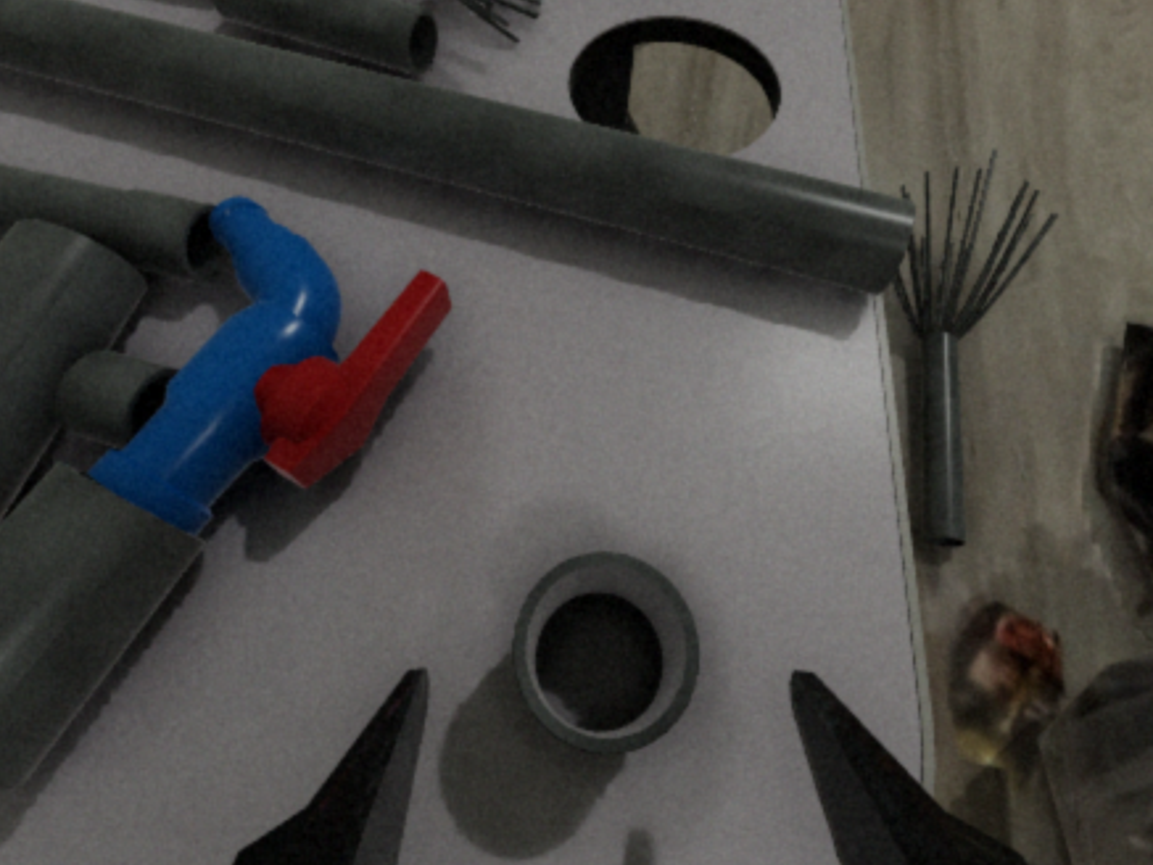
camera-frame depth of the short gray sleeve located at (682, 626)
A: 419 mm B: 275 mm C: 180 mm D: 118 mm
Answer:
D
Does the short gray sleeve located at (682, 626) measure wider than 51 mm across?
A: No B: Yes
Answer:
A
